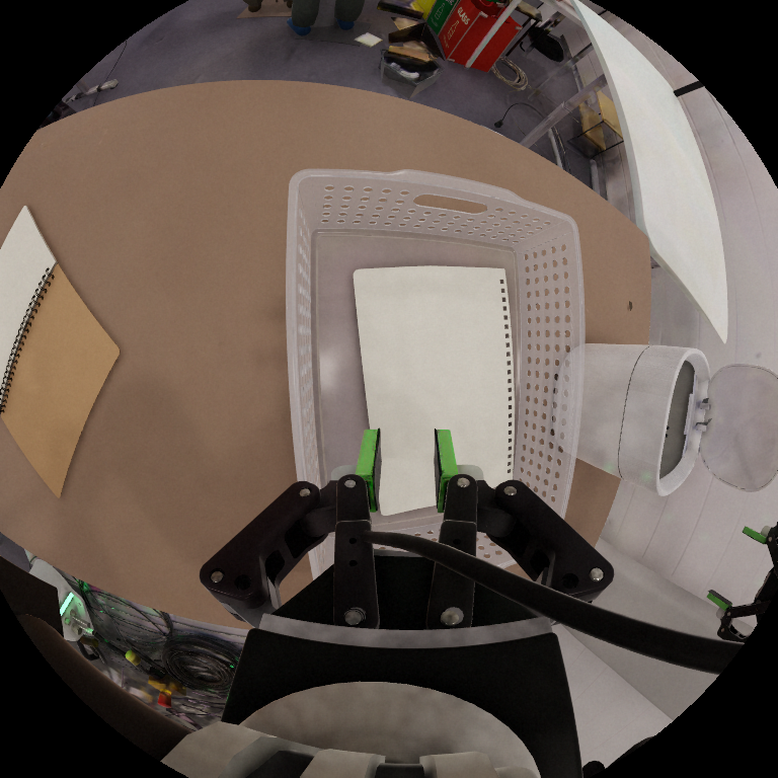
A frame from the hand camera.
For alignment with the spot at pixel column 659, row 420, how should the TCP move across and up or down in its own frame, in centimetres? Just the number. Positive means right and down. 19.3, -0.5
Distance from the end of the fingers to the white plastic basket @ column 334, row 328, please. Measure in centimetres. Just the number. 11.4
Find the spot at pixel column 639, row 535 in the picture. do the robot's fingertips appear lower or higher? higher
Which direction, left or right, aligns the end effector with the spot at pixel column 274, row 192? left
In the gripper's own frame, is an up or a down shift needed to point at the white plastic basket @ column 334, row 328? up
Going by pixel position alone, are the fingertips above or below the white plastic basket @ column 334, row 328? below
